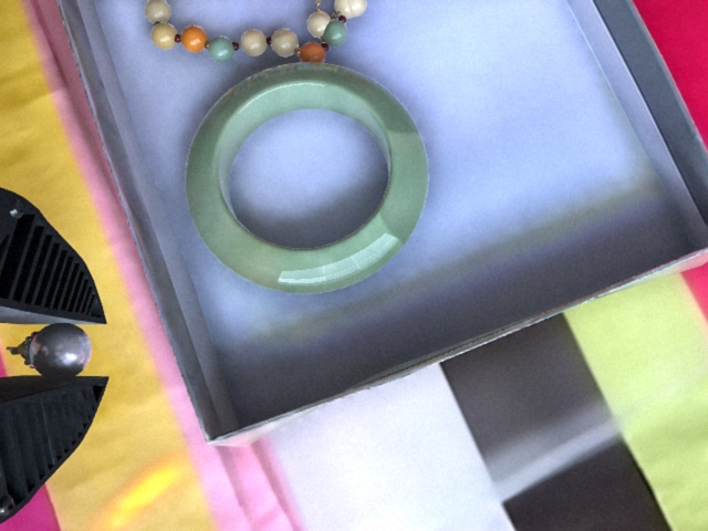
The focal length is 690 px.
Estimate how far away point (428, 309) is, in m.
0.24
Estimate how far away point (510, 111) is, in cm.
25.3
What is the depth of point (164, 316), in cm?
20.6
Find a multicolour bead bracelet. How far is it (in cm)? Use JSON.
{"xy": [321, 20], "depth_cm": 25.1}
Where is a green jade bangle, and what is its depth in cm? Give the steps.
Position in the image: (351, 254)
Edge pixels: (221, 263), (391, 93)
Size in the image = √((391 - 221)² + (263 - 93)²) = 240 px
True size ≈ 8.2 cm
Distance = focal length × true size / size in the image = 690 × 8.2 / 240 = 23.6 cm
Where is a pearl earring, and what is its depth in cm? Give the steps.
Position in the image: (56, 356)
Edge pixels: (28, 364), (89, 338)
Size in the image = √((89 - 28)² + (364 - 338)²) = 66 px
True size ≈ 1.6 cm
Distance = focal length × true size / size in the image = 690 × 1.6 / 66 = 16.7 cm
